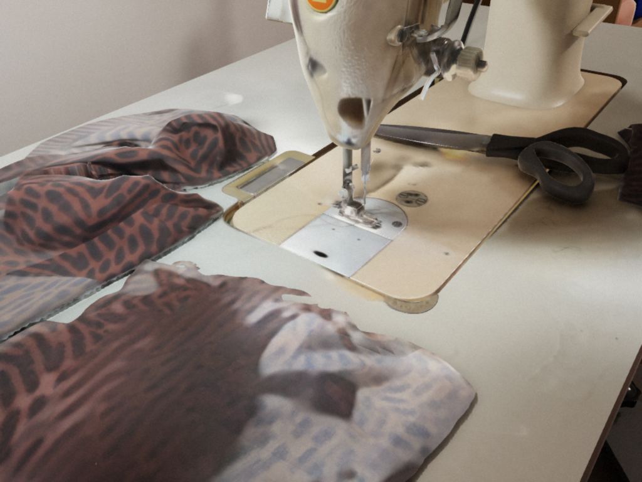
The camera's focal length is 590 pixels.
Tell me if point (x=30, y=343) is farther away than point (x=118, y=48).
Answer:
no
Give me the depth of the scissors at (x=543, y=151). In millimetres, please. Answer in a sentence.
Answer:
That's 485 mm.
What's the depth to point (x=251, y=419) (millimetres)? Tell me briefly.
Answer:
282 mm, roughly.
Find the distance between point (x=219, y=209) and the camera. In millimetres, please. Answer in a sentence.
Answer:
Its depth is about 459 mm.
